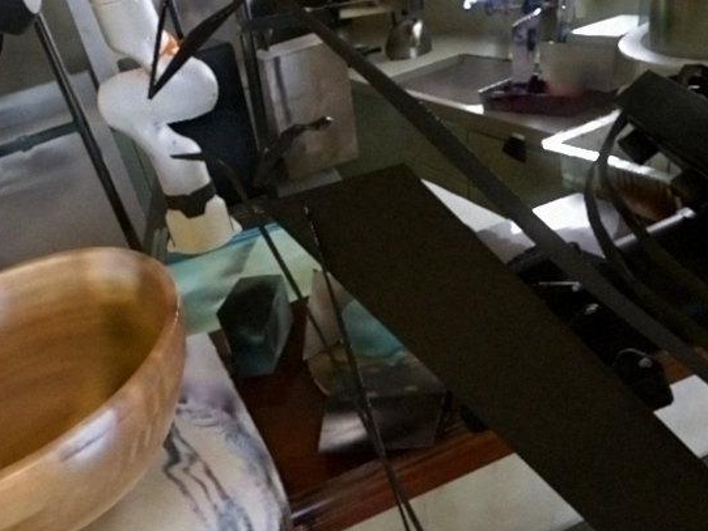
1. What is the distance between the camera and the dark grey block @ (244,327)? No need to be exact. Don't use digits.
forty-eight centimetres
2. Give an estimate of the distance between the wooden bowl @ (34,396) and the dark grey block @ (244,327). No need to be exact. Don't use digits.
twenty centimetres
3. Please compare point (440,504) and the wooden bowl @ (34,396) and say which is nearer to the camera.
the wooden bowl @ (34,396)
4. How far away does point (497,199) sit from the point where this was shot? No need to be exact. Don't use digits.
fifteen centimetres
